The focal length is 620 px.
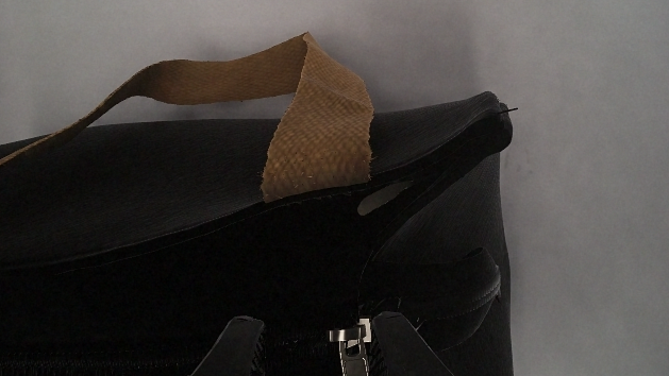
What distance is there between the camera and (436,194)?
148 millimetres

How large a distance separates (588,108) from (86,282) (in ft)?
0.866

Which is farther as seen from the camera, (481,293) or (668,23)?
(668,23)

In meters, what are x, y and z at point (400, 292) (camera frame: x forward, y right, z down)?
(0.155, 0.017, 0.026)

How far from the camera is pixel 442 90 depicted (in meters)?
0.331

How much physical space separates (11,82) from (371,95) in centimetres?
20.9

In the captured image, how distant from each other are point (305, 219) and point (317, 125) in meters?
0.026

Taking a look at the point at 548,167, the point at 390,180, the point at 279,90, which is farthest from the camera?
the point at 548,167

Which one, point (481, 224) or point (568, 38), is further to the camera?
point (568, 38)

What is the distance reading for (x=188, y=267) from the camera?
0.163 metres

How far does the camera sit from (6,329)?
0.153 meters

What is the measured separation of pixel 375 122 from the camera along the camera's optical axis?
20.7 cm

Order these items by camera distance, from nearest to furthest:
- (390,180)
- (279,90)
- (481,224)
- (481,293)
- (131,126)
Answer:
(390,180), (481,293), (481,224), (131,126), (279,90)

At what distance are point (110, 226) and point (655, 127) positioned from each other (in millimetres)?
273

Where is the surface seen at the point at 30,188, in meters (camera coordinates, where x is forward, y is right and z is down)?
(0.226, -0.111, 0.000)

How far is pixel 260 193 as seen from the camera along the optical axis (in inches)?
6.95

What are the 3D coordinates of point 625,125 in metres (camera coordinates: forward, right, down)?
(0.320, 0.151, -0.032)

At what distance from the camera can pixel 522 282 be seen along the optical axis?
0.324 m

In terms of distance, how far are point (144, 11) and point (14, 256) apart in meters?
0.216

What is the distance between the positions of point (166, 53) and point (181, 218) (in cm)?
20.2

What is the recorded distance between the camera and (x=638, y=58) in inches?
12.60

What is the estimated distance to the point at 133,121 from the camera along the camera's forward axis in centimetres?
34.9

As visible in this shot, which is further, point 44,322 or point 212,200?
point 212,200
